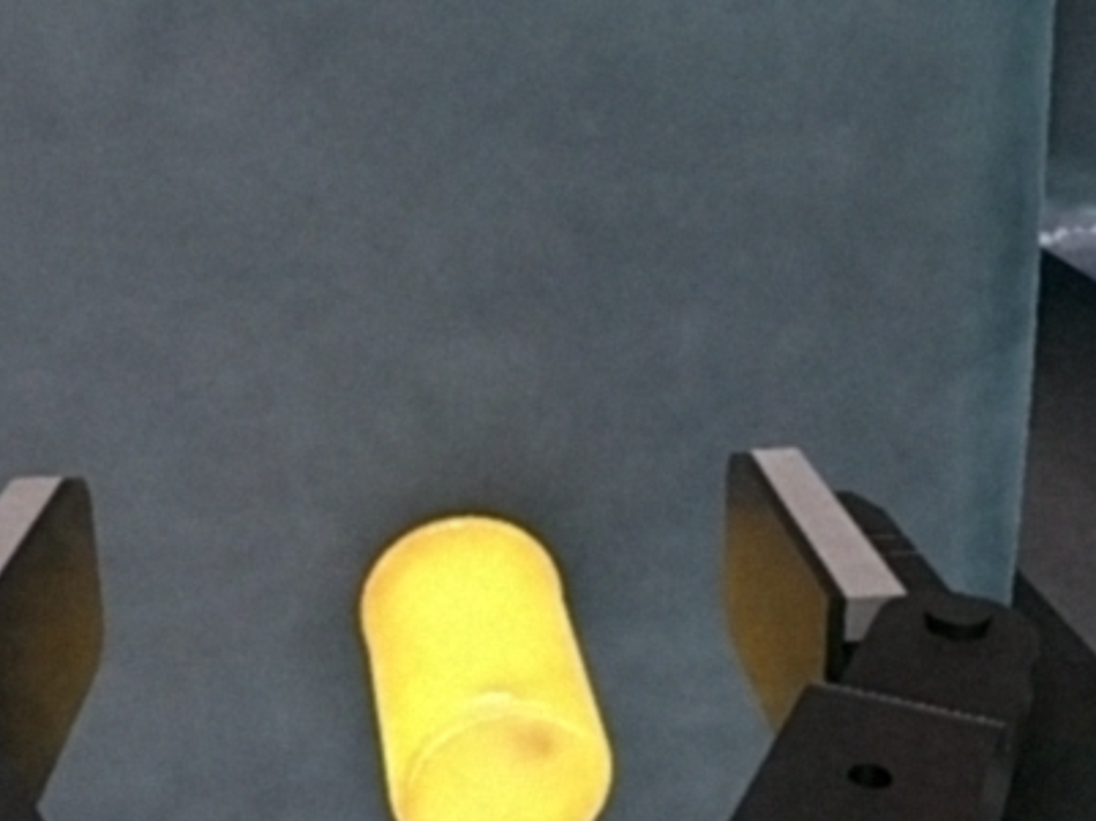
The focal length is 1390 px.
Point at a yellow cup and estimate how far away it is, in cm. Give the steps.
Location: (470, 745)
Edges: (376, 699), (583, 665)
Span in the image = √((583 - 376)² + (699 - 665)²) = 210 px
True span ≈ 3.4 cm
Distance from the camera = focal length × true span / span in the image = 1390 × 3.4 / 210 = 22.5 cm
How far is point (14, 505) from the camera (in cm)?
13.6
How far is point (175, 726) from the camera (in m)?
0.260
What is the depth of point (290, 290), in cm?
23.2
